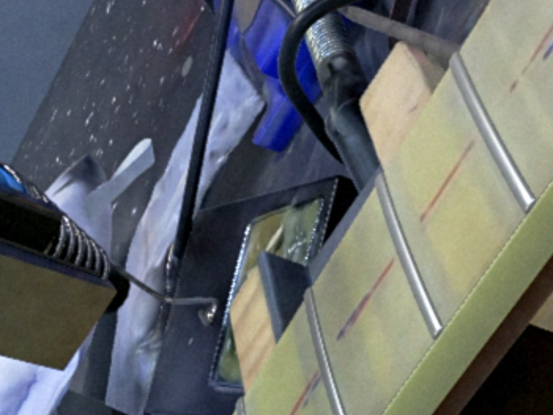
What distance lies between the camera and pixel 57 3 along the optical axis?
96.1 centimetres

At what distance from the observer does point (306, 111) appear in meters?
0.444

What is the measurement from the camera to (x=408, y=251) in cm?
24.3

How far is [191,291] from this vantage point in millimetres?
549

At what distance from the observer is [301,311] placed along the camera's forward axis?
10.89 inches

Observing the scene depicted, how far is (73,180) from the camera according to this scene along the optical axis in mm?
598

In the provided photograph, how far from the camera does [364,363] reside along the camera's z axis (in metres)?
0.246

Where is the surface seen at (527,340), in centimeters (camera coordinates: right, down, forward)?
(4.5, 2.4, 25.6)

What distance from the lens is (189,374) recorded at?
20.59 inches

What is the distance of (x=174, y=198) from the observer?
59.7cm

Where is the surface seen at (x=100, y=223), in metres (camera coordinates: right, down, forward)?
(-0.076, 0.007, 0.611)
